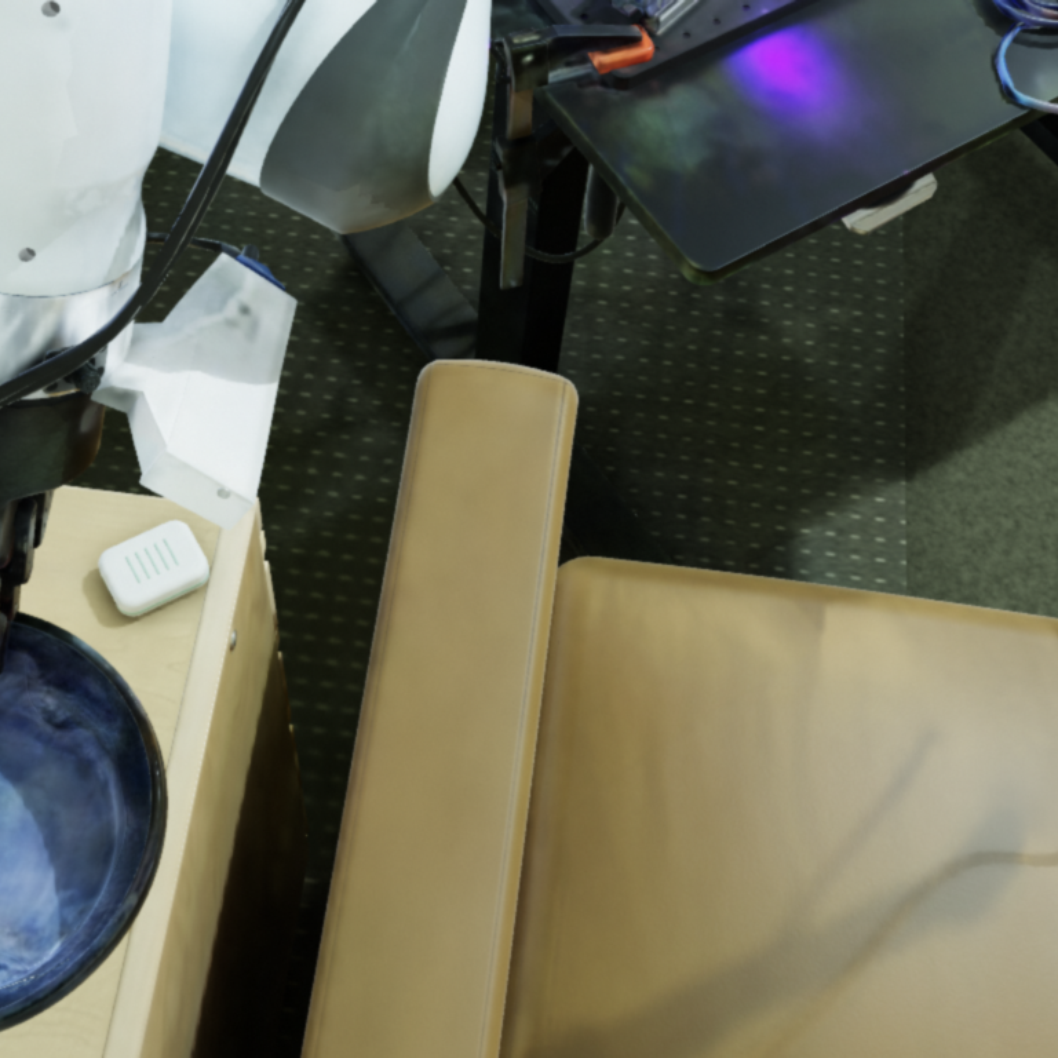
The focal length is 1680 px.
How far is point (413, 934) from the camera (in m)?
0.920
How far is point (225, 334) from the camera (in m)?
0.650
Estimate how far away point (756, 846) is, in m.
1.179
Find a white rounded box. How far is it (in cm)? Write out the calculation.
Position in the image: (166, 558)
Endpoints: (108, 589), (199, 546)
Apparent span = √((199 − 108)² + (589 − 546)²) = 101 px
Physical span ≈ 5.7 cm
Depth = focal length × physical span / apparent span = 1680 × 5.7 / 101 = 94.8 cm
